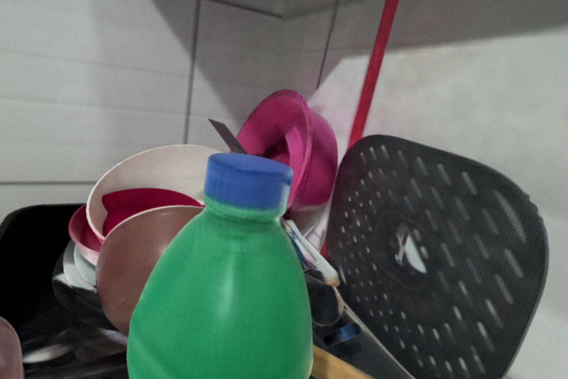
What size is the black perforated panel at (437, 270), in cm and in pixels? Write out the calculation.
Physical span ≈ 21.7 cm
Edge pixels: (325, 233), (538, 304)
Apparent span = √((538 - 325)² + (304 - 233)²) = 225 px
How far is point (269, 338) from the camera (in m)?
0.105
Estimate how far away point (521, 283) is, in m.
0.220
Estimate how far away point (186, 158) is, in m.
0.471
